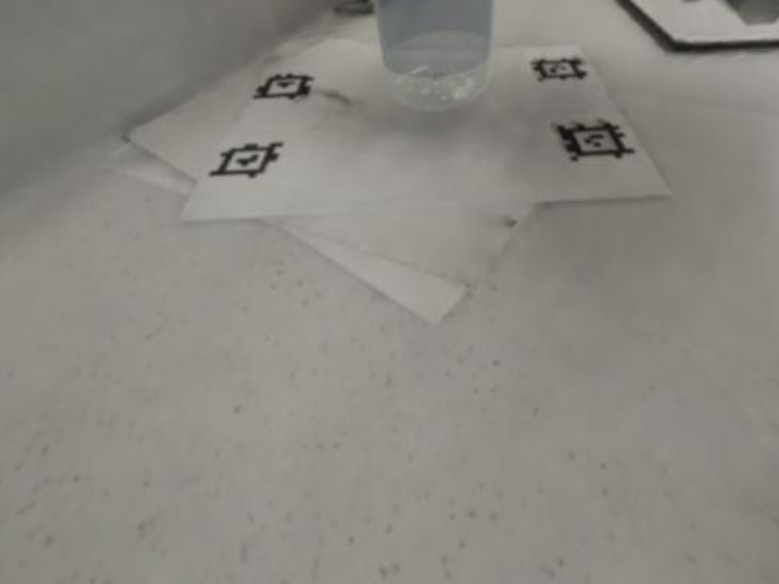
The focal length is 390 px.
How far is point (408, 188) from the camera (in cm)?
22.5
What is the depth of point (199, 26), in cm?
31.4
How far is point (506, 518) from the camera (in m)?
0.122
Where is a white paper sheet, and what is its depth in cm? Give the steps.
Pixel: (531, 125)
Edges: (223, 139), (623, 117)
Apparent size = sqrt((623 - 223)^2 + (139 - 117)^2) = 401 px
Physical size ≈ 27.7 cm
Distance = focal length * physical size / apparent size = 390 * 27.7 / 401 = 26.9 cm
